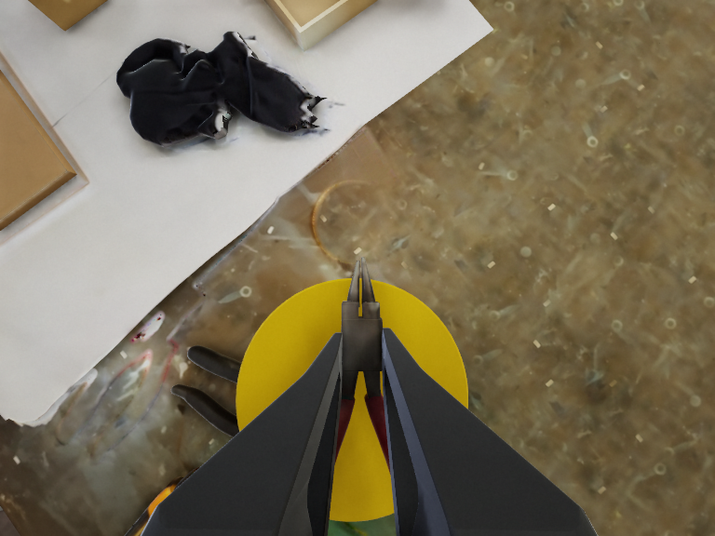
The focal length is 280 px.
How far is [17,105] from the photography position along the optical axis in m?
0.268

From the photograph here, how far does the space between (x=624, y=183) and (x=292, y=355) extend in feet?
1.136

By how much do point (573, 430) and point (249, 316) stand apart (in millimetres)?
321

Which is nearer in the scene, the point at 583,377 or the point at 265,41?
the point at 583,377

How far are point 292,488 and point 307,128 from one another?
29.2 centimetres

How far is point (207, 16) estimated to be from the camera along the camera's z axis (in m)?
0.284

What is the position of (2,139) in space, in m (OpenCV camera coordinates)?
(-0.339, -0.123, 0.266)

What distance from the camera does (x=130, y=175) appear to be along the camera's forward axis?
27.5 cm

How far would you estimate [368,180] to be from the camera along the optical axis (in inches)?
10.81

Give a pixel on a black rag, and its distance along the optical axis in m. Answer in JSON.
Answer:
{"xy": [151, 74], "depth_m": 0.262}

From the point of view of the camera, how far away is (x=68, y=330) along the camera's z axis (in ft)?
0.868

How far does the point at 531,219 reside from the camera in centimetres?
27.1

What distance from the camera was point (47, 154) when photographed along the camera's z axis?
26.5 centimetres

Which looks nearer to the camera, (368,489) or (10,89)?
(368,489)

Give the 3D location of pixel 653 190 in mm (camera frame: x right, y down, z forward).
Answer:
(289, -76, 272)

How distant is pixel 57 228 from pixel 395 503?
0.375 m

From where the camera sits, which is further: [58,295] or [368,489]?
[58,295]

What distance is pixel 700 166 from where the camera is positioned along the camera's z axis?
10.77 inches
